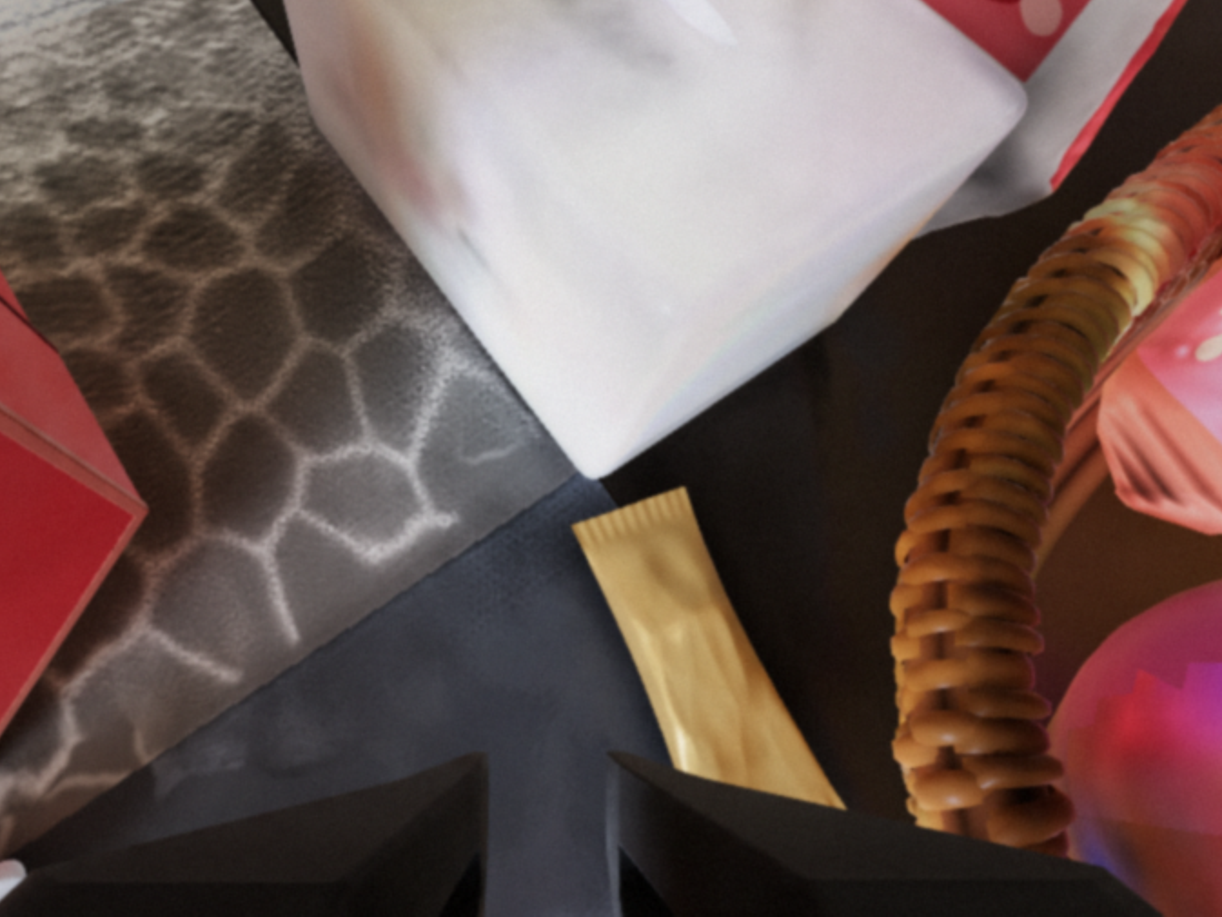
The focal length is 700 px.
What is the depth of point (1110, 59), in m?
0.141
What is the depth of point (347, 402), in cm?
20.6
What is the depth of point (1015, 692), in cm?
11.0
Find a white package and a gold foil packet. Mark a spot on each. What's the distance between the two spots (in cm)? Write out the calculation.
White package: at (611, 133), depth ≈ 13.1 cm
Gold foil packet: at (754, 727), depth ≈ 16.7 cm
Gap across the image ≈ 13.4 cm
Depth gap = 16.7 − 13.1 = 3.6 cm
Straight-line distance = √(gap across the image² + depth gap²) = √(13.4² + 3.6²) = 13.9 cm
